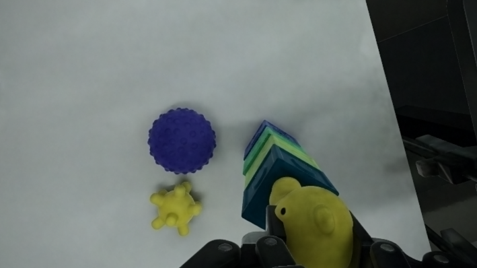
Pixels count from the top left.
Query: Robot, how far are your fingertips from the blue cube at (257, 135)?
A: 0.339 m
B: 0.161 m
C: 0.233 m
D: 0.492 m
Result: C
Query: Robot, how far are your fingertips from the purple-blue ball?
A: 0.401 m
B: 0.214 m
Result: B
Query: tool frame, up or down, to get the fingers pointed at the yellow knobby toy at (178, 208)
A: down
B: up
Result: A
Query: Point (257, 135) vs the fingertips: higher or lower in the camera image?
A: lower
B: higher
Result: B
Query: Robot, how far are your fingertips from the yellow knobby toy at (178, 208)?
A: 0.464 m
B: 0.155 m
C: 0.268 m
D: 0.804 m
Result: C
